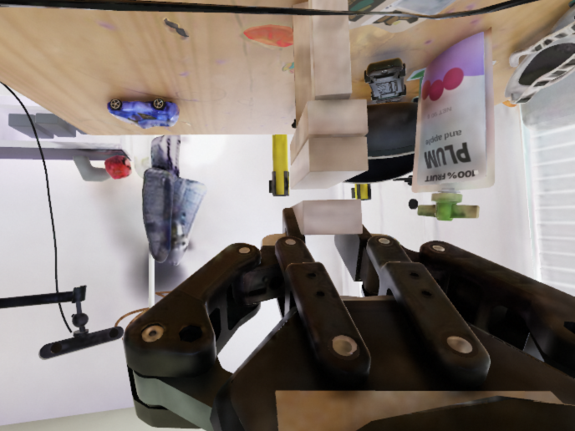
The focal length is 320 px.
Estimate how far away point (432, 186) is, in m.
0.258
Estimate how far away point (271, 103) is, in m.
0.341
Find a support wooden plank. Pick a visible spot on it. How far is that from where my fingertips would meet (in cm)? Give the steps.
Where the fingertips would meet: at (314, 224), depth ≈ 17.2 cm
Support wooden plank: at (328, 84), depth ≈ 12.6 cm
Forward = object depth - fingertip depth = 12.6 - 17.2 = -4.6 cm
Right of the fingertips ≈ -0.3 cm
Down from the fingertips ≈ -6.0 cm
Straight-line distance = sqrt(forward^2 + right^2 + down^2) = sqrt((-4.6)^2 + (-0.3)^2 + (-6.0)^2) = 7.6 cm
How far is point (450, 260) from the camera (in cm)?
11.2
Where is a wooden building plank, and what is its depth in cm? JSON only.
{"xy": [340, 212], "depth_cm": 13.1}
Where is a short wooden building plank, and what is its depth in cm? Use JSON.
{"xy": [318, 158], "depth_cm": 13.3}
